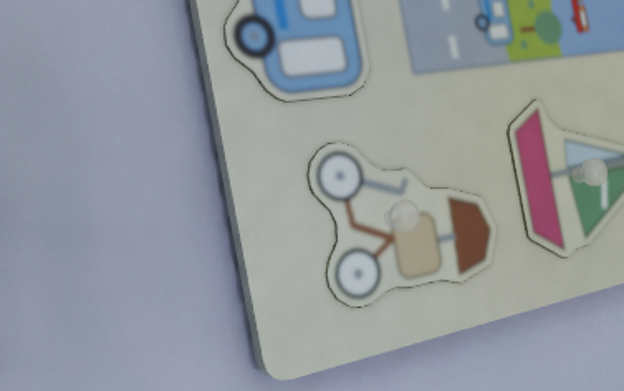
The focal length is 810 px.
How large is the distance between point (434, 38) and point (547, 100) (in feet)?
0.15

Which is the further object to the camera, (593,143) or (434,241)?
(593,143)

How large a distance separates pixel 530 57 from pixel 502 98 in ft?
0.06

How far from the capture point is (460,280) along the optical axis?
23.7 cm

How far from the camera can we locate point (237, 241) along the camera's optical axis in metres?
0.21

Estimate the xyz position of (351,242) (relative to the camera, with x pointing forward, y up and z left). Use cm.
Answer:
(22.4, -1.3, -1.1)

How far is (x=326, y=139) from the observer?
22.5cm

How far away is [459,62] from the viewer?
246 mm

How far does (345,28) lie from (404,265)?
0.07 metres

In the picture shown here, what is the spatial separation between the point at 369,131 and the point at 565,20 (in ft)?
0.28

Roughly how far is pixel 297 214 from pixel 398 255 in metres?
0.03

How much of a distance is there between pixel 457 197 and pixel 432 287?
28 millimetres

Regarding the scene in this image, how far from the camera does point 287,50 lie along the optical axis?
222 mm

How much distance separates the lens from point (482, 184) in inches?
9.64

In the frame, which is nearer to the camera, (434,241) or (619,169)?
(434,241)

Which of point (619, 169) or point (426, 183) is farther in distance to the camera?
point (619, 169)

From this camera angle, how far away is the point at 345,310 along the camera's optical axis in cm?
22.2

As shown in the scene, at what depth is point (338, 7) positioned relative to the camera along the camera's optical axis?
230 millimetres

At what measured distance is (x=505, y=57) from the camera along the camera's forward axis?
9.99 inches

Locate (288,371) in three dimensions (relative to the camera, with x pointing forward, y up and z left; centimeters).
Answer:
(21.3, -4.6, 0.6)

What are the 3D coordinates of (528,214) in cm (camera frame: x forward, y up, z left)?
(25.0, -0.6, -6.7)
